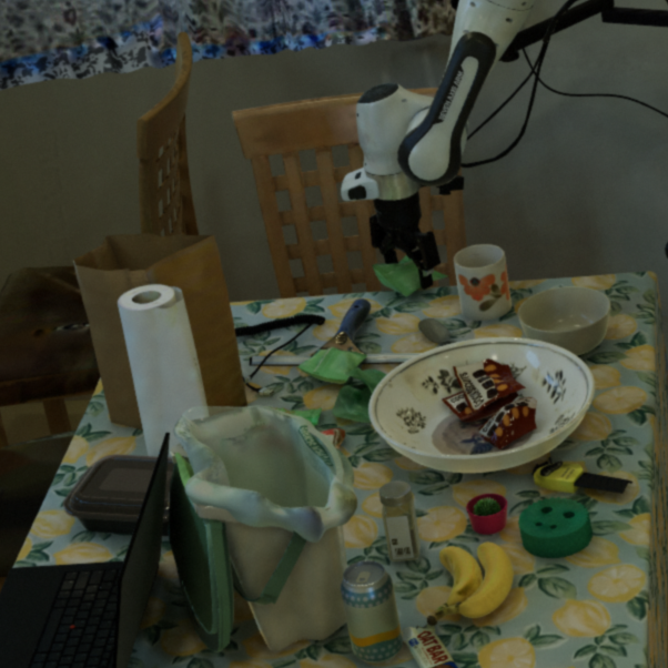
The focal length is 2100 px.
Please give distance of the large white patterned bowl at <394, 412> from the chair at <337, 114>. Answer in m. Leave out the unit.

0.87

Now find how far the green round disc at <574, 530> is from pixel <625, 353>. Answer in m. Leave out the unit.

0.53

Can you tell how far pixel <406, 299> is from the camera (m)? Leave out the unit.

3.50

Is the large white patterned bowl at <394, 412> more than 7 m from where the picture was taken?

no

Tell me which of the chair at <337, 114> and pixel <499, 463> is more distant from the lens.

chair at <337, 114>

